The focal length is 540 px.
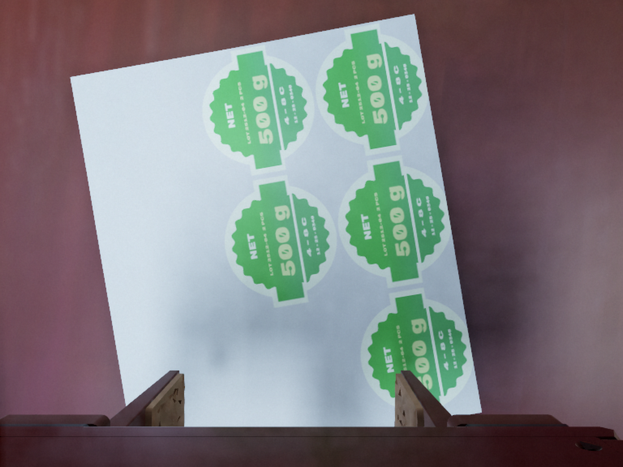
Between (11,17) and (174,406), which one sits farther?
(11,17)

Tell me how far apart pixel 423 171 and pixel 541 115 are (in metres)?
0.059

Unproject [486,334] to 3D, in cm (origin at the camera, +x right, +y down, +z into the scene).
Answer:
(7.9, 4.5, 24.2)

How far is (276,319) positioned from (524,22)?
174mm

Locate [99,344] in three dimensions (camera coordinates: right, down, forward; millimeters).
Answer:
(-97, 51, 247)

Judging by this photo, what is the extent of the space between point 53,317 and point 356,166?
0.155 m

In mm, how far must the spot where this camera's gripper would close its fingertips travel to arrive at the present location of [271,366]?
51

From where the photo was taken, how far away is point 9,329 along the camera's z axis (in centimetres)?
24.8

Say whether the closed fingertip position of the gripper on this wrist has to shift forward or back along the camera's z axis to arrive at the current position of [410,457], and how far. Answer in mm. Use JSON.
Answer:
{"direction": "back", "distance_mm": 95}

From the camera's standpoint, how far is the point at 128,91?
0.800 feet

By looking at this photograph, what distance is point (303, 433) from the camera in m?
0.109

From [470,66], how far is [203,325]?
16.8 cm

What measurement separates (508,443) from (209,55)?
0.202m

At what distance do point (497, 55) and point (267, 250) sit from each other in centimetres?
13.6

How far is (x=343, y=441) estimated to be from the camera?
0.345 ft

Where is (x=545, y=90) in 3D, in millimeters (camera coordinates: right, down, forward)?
(105, -64, 241)

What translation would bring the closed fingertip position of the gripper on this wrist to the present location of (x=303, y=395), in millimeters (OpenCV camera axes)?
(4, 12, 49)

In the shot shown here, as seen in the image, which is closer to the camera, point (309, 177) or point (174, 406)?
point (174, 406)

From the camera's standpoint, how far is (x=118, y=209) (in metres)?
0.244

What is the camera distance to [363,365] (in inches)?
9.52

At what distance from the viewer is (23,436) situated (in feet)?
0.353

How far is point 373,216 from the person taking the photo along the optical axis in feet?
0.791

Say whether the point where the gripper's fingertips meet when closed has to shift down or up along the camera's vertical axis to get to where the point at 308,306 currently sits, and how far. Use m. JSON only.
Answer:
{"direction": "up", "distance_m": 0.028}

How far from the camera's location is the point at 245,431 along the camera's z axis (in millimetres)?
110
